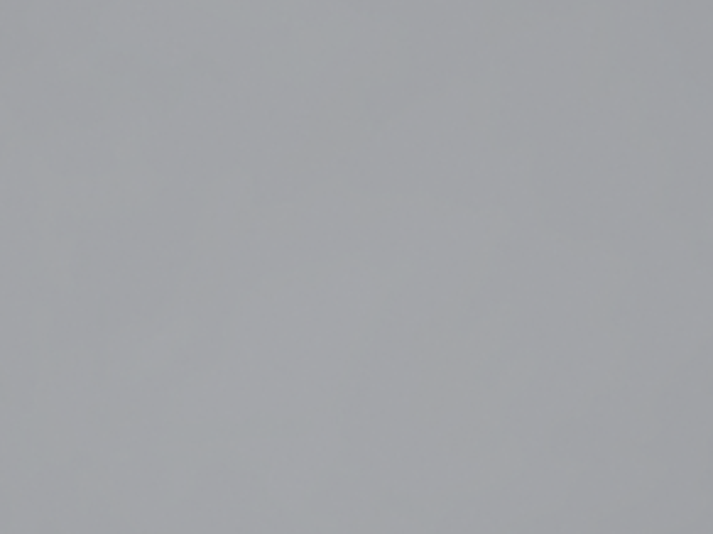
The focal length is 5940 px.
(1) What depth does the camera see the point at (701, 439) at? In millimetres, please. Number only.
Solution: 446
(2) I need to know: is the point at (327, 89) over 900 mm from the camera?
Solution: No
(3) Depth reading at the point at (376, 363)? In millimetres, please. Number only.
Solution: 447
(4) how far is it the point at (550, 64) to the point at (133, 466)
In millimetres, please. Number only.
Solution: 49
